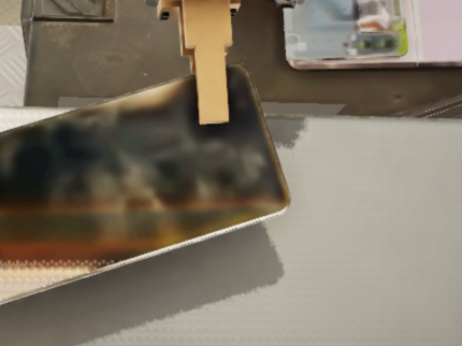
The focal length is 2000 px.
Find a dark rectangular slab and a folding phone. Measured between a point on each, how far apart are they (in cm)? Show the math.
Dark rectangular slab: at (72, 212), depth ~ 91.4 cm
Folding phone: at (458, 25), depth ~ 129.4 cm
Gap across the image ~ 25.3 cm
Depth gap = 129.4 - 91.4 = 38.0 cm
Distance = sqrt(gap across the image**2 + depth gap**2) = sqrt(25.3**2 + 38.0**2) = 45.7 cm
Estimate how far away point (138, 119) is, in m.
0.923
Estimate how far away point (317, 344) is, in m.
0.938
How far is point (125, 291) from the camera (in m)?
0.951
